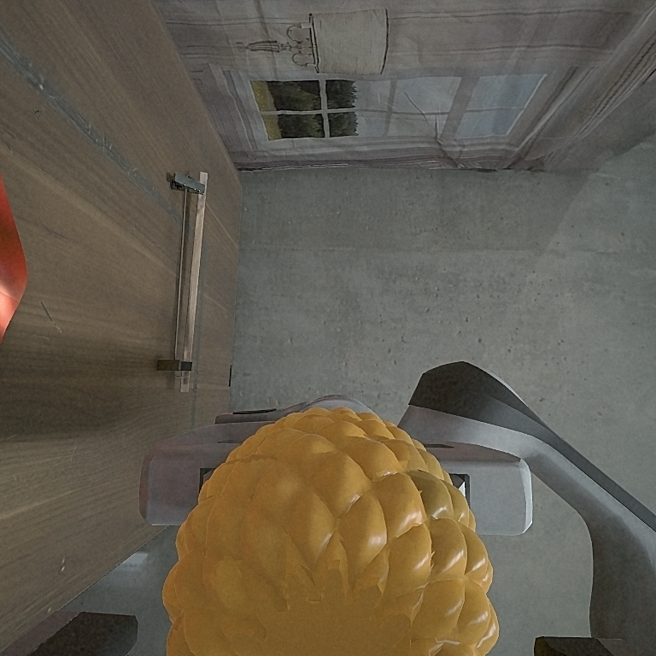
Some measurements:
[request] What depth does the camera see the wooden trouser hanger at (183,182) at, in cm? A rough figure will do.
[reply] About 59 centimetres.
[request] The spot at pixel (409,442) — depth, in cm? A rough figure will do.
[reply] About 12 centimetres.
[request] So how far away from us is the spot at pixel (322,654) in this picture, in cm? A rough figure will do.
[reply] About 8 centimetres.
